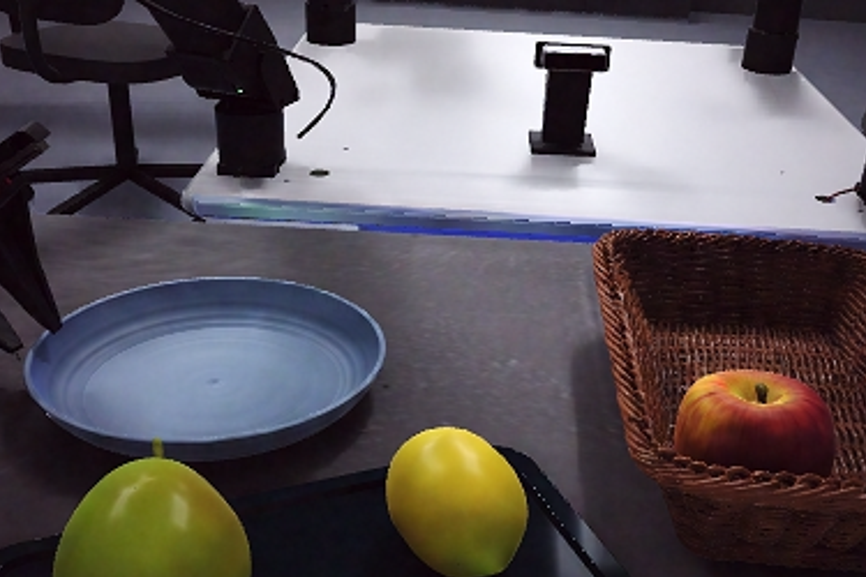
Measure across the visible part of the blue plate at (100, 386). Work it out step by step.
Physical span: about 19.4 cm
Opposite edges: (23, 369), (381, 369)
Apparent span = 381 - 23 = 358 px
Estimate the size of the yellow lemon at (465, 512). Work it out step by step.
Physical span: about 7.0 cm
Opposite edges: (400, 447), (512, 559)
Apparent span = sqrt((512 - 400)^2 + (559 - 447)^2) = 158 px
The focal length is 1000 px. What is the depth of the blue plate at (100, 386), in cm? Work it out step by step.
Depth = focal length * physical span / apparent span = 1000 * 19.4 / 358 = 54.2 cm
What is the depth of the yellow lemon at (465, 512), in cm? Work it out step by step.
Depth = focal length * physical span / apparent span = 1000 * 7.0 / 158 = 44.3 cm
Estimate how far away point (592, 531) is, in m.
0.47
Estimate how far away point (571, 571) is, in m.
0.45
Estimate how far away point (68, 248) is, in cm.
75.2
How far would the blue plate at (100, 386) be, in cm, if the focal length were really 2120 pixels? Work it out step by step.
Depth = focal length * physical span / apparent span = 2120 * 19.4 / 358 = 114.9 cm
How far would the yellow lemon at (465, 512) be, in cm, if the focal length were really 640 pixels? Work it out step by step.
Depth = focal length * physical span / apparent span = 640 * 7.0 / 158 = 28.4 cm
